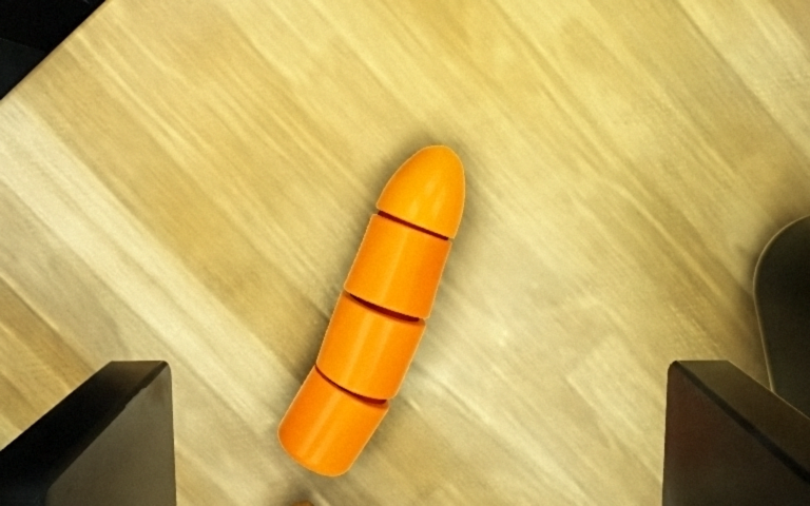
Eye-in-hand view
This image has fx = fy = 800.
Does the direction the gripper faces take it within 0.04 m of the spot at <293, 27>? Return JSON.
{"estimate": false}
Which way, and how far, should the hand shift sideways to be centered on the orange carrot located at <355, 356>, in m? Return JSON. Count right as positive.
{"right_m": -0.020}
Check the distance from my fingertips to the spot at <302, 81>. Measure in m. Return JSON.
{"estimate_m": 0.228}
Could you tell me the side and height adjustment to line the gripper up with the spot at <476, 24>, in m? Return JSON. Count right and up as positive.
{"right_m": 0.026, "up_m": 0.077}
